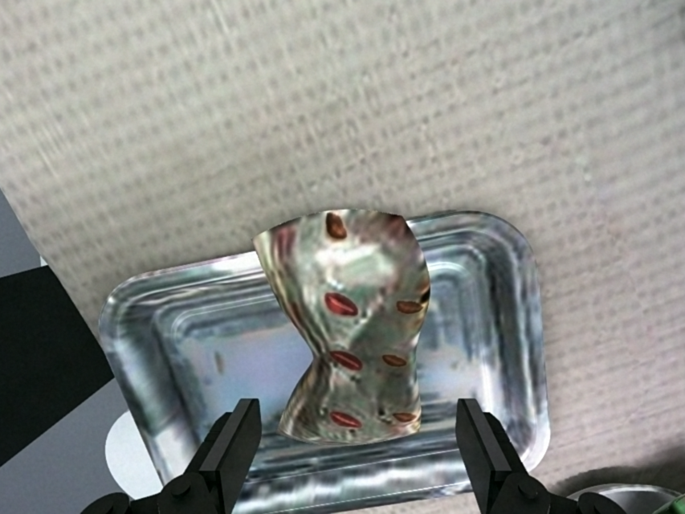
depth to point (x=357, y=332) ... 17.1 cm
depth reading for point (x=315, y=367) ... 18.9 cm
depth at point (x=380, y=359) ... 17.9 cm
point (x=311, y=486) depth from viewpoint ... 23.9 cm
point (x=26, y=287) distance to camera ... 33.1 cm
depth to point (x=512, y=440) ... 21.6 cm
point (x=26, y=287) to point (x=191, y=381) dist ... 22.6 cm
distance camera to point (x=191, y=381) ... 23.2 cm
